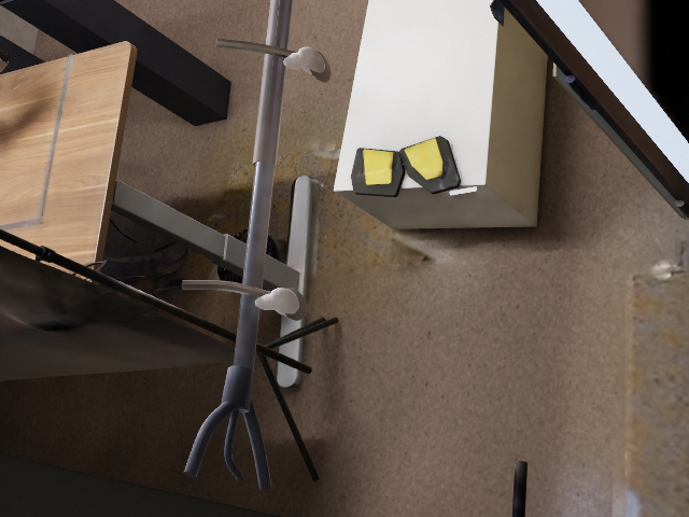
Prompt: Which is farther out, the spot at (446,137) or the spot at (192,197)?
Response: spot at (192,197)

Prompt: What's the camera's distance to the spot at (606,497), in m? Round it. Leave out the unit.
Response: 2.7

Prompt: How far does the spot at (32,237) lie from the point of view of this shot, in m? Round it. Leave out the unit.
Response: 2.8

